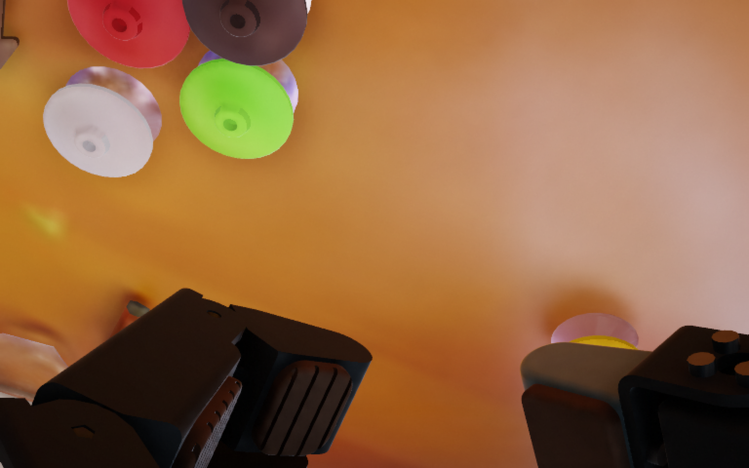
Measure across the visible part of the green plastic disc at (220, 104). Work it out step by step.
Actual size ≈ 2.4 cm
Opposite edges: (179, 99), (293, 113)
Apparent size = sqrt((293 - 179)^2 + (113 - 99)^2) = 115 px
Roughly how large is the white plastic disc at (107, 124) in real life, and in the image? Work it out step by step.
Actual size ≈ 2.4 cm
Opposite edges: (66, 83), (146, 163)
Apparent size = sqrt((146 - 66)^2 + (163 - 83)^2) = 113 px
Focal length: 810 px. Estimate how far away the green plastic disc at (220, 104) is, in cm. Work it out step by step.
Distance = focal length * actual size / apparent size = 810 * 2.4 / 115 = 16.9 cm
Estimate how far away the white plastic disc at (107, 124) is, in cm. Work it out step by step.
Distance = focal length * actual size / apparent size = 810 * 2.4 / 113 = 17.2 cm
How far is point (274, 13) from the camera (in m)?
0.15
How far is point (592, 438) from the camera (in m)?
0.13
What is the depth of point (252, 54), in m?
0.16
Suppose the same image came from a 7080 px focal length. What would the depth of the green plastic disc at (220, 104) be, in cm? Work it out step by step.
Distance = focal length * actual size / apparent size = 7080 * 2.4 / 115 = 147.8 cm
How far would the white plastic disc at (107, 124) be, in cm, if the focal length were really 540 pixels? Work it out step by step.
Distance = focal length * actual size / apparent size = 540 * 2.4 / 113 = 11.5 cm
